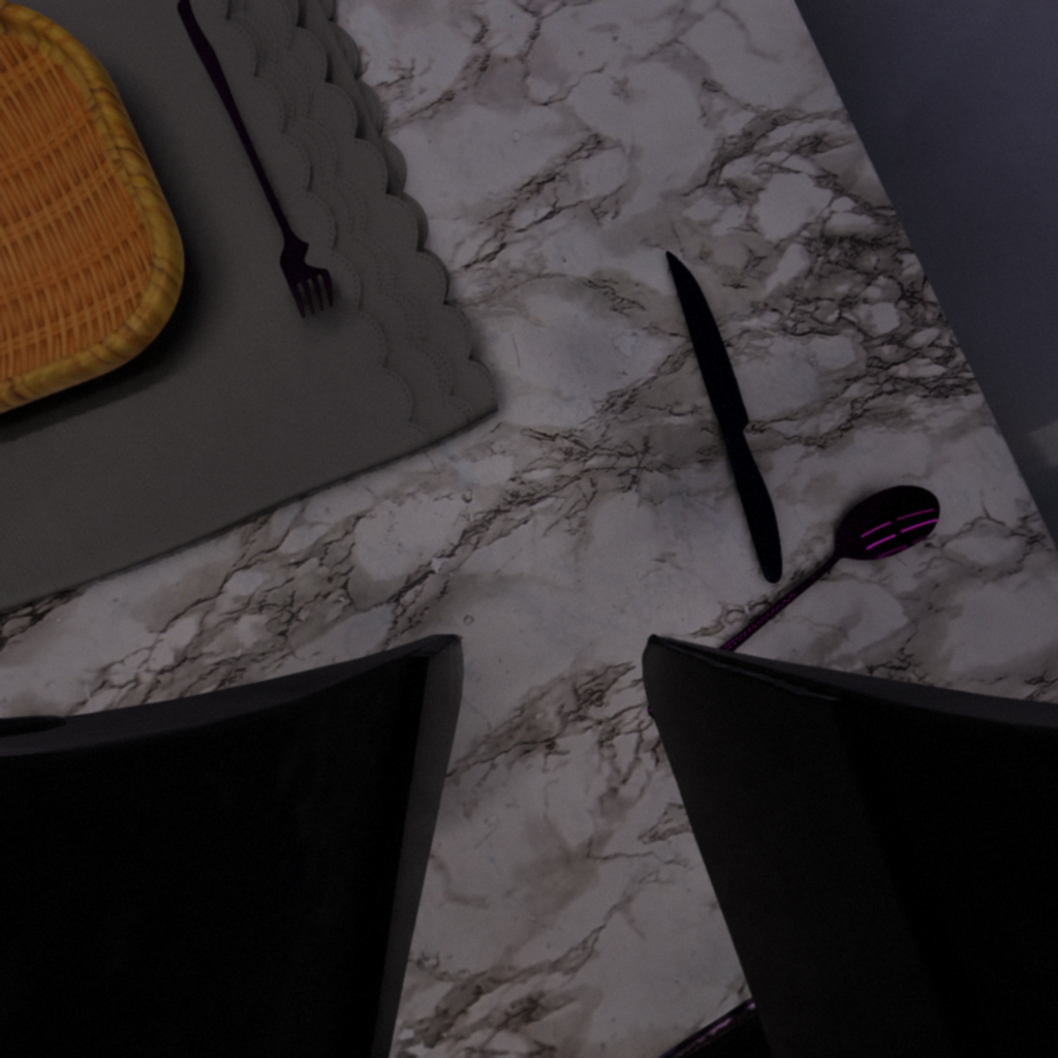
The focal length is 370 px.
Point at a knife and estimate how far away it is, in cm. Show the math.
Pixel: (759, 517)
Edges: (684, 264), (780, 578)
Apparent size = √((780 - 684)² + (578 - 264)²) = 328 px
Actual size ≈ 20.6 cm
Distance = focal length · actual size / apparent size = 370 · 20.6 / 328 = 23.2 cm
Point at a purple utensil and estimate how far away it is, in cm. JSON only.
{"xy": [884, 530], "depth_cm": 23.1}
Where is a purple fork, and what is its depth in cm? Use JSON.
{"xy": [298, 253], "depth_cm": 21.3}
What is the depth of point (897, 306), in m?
0.248
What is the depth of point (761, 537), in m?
0.227
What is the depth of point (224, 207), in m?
0.212
